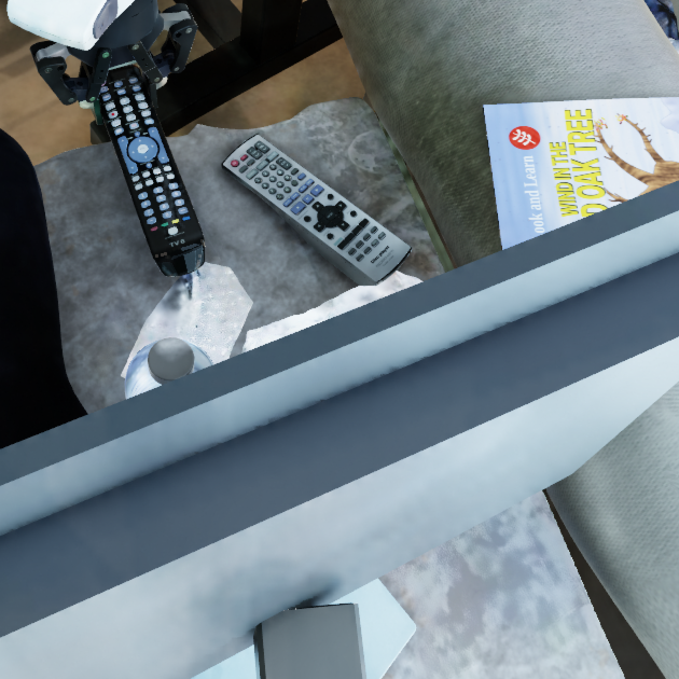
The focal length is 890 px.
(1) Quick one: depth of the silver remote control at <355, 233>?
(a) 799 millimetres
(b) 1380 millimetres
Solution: (a)
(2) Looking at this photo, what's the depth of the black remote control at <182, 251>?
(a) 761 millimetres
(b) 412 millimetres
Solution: (a)
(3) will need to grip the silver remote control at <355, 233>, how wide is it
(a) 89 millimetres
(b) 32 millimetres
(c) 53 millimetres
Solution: (c)
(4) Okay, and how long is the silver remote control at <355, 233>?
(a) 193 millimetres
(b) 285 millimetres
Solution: (a)
